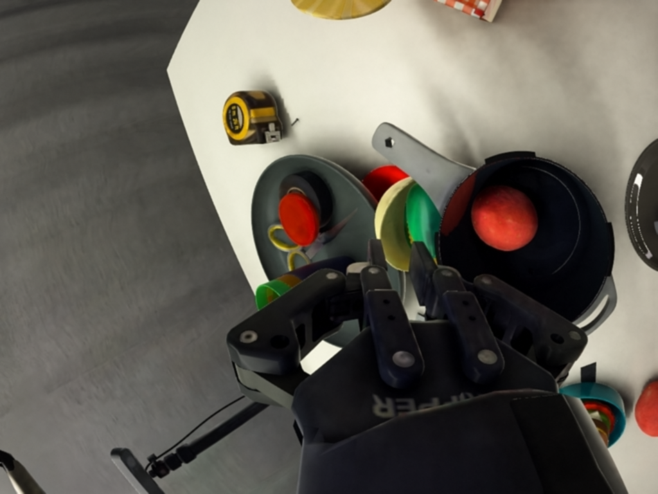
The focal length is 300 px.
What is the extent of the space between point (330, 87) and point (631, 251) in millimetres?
330

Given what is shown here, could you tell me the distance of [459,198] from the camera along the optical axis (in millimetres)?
187

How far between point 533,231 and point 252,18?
1.361 ft

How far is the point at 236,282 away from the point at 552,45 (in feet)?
3.326

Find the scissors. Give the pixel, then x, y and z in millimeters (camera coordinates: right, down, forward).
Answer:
(328, 237), at (-1, -11, 353)

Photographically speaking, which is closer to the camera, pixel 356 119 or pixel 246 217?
pixel 356 119

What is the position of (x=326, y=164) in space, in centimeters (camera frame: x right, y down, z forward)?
(-0.2, -7.7, 27.1)

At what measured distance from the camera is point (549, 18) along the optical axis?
132 millimetres

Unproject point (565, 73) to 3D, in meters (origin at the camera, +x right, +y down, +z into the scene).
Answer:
(0.177, -0.130, 0.145)

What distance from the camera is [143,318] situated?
763 millimetres

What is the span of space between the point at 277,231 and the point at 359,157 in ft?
0.594

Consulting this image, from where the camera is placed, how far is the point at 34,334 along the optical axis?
1.635 feet

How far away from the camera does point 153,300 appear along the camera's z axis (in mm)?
789

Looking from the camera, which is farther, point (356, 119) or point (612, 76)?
point (356, 119)

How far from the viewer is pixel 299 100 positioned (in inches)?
12.61

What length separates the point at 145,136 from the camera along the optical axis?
0.850m

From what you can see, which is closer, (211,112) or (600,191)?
(600,191)

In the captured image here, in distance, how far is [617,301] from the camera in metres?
0.168
